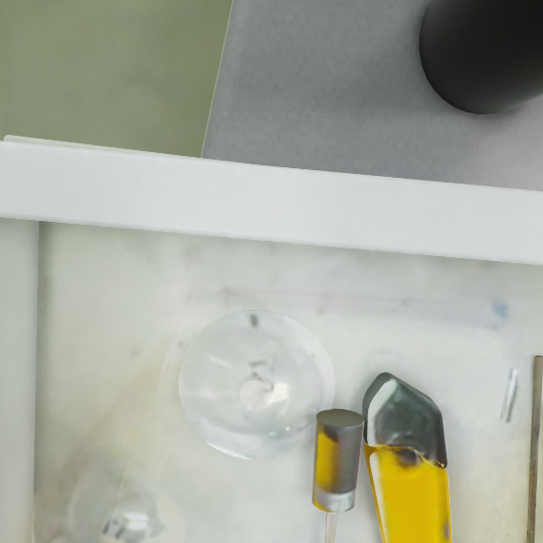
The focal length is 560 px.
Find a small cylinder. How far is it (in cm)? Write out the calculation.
Location: (339, 425)
Opposite edges: (311, 493), (356, 496)
Span in pixels = √((356 − 311)² + (496 − 493)²) = 45 px
Actual span ≈ 1.4 cm
Depth = focal length × actual span ÷ span in pixels = 560 × 1.4 ÷ 45 = 17.4 cm
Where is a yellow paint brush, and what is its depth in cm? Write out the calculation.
Location: (405, 451)
Opposite edges: (380, 532), (451, 527)
Span in pixels = √((451 − 380)² + (532 − 527)²) = 71 px
Actual span ≈ 2.3 cm
Depth = focal length × actual span ÷ span in pixels = 560 × 2.3 ÷ 71 = 18.1 cm
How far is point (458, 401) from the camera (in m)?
0.183
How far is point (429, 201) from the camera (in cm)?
13.1
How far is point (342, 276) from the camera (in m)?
0.173
